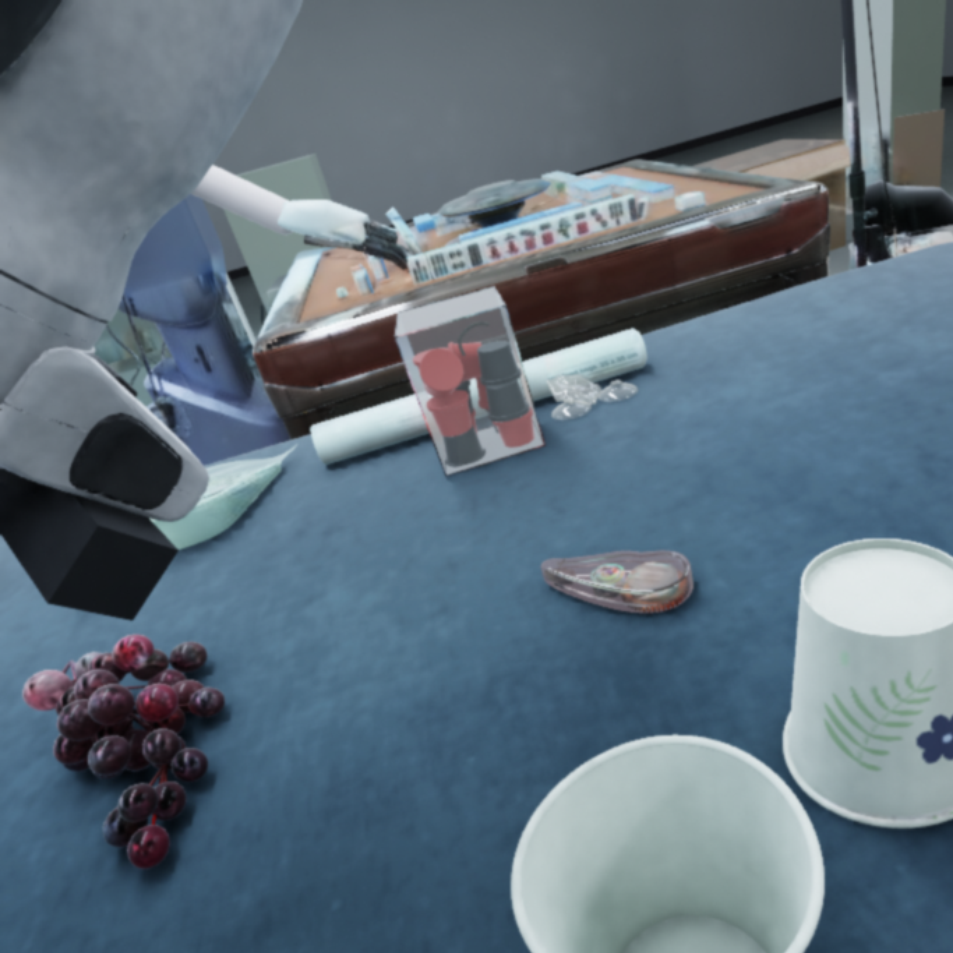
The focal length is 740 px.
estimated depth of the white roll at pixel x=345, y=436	25.4 inches
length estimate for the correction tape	3.4 inches
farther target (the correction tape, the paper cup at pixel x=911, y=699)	The correction tape
